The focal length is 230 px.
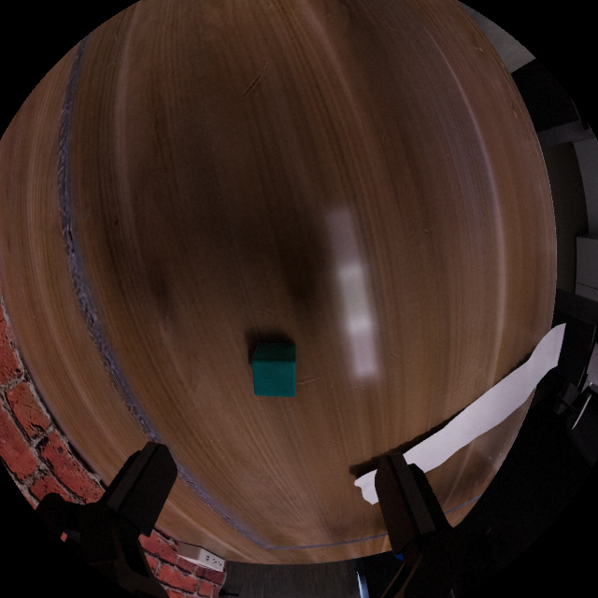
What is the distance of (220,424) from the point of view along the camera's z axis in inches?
6.94

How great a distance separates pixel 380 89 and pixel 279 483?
372 millimetres

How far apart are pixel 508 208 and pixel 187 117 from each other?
10.29 inches

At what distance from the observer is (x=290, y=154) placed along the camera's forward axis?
0.412ft

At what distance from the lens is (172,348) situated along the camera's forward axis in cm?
15.8

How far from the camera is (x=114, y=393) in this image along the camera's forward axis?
0.173m

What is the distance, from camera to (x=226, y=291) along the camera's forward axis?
0.483ft

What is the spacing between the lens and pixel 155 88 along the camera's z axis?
4.15 inches

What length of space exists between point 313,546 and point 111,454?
0.404m

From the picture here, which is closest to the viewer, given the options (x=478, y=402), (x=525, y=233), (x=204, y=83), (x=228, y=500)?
(x=204, y=83)

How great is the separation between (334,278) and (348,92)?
13.2cm

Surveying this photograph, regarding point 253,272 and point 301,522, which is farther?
point 301,522

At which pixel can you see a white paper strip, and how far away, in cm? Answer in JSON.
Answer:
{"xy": [500, 407], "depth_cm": 17.7}

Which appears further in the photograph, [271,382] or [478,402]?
[478,402]

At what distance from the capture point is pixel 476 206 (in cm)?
13.1

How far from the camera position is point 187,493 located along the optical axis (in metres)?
0.217

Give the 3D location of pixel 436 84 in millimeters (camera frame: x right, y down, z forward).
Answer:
(110, -171, 105)

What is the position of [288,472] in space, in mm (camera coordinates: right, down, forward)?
(-11, 178, 194)
